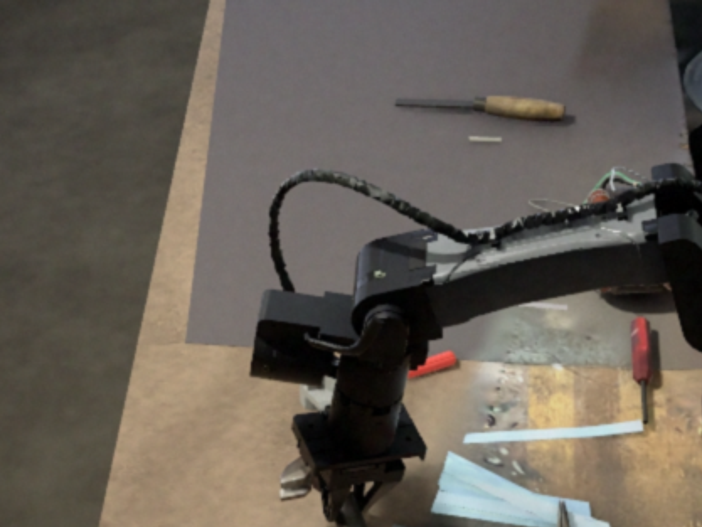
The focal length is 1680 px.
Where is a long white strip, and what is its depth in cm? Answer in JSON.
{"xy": [483, 438], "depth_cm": 160.4}
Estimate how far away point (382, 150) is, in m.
1.939
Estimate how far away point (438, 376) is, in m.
1.668
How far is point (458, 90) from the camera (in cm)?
202.3
